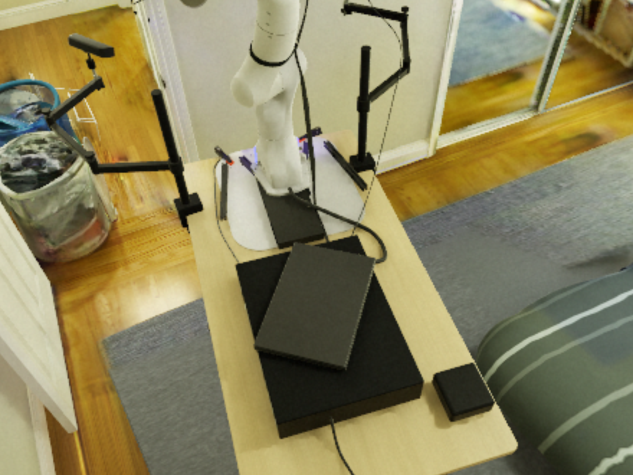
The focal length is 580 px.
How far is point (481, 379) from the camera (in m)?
1.396
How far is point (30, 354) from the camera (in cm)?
202.4
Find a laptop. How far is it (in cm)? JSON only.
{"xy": [311, 297], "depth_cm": 148.9}
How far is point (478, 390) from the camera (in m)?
1.377
